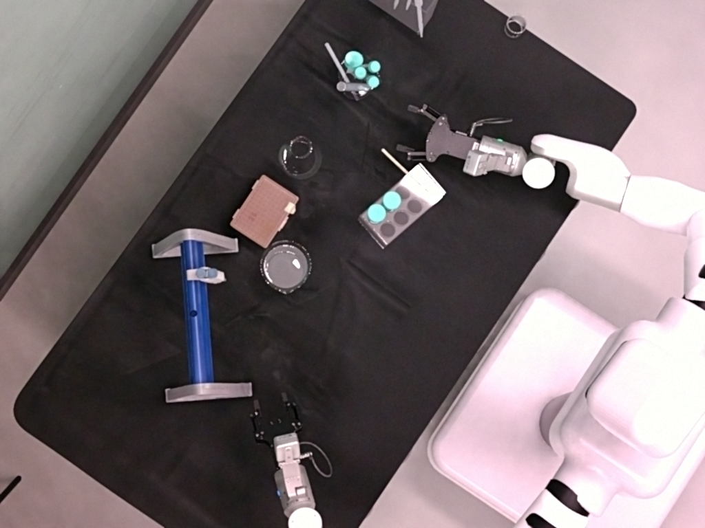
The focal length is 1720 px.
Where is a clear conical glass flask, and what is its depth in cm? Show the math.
Pixel: (292, 155)
Opposite edges: (278, 157), (322, 157)
Apparent span = 322 − 278 = 44 px
Physical span ≈ 8.3 cm
Distance from the camera = focal length × physical span / apparent span = 1720 × 8.3 / 44 = 324.5 cm
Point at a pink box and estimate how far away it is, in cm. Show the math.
Pixel: (257, 209)
Opposite edges: (248, 237), (282, 187)
Apparent span = √((282 − 248)² + (237 − 187)²) = 60 px
Physical span ≈ 11.4 cm
Distance from the camera = focal length × physical span / apparent span = 1720 × 11.4 / 60 = 326.8 cm
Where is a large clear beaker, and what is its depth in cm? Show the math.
Pixel: (284, 256)
Opposite edges: (267, 247), (303, 283)
Apparent span = √((303 − 267)² + (283 − 247)²) = 51 px
Physical span ≈ 9.4 cm
Distance from the camera = focal length × physical span / apparent span = 1720 × 9.4 / 51 = 317.0 cm
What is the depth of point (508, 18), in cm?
333.9
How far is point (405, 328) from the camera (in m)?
3.280
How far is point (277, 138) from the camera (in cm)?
330.0
